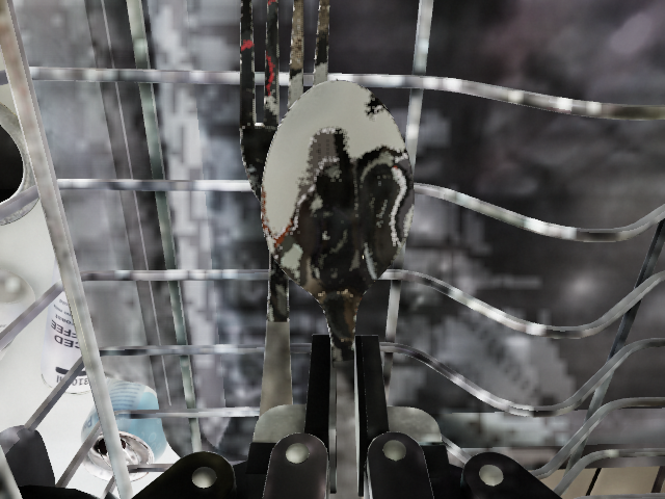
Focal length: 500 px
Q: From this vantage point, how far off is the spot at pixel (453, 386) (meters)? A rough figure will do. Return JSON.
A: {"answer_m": 0.24}
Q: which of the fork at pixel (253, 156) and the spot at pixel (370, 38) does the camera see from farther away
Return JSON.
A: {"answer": "spot at pixel (370, 38)"}
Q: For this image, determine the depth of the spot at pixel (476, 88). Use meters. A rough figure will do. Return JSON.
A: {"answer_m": 0.13}
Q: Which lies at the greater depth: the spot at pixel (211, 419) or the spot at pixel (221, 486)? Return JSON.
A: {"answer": "spot at pixel (211, 419)"}
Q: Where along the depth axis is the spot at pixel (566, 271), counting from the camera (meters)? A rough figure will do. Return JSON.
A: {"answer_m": 0.21}
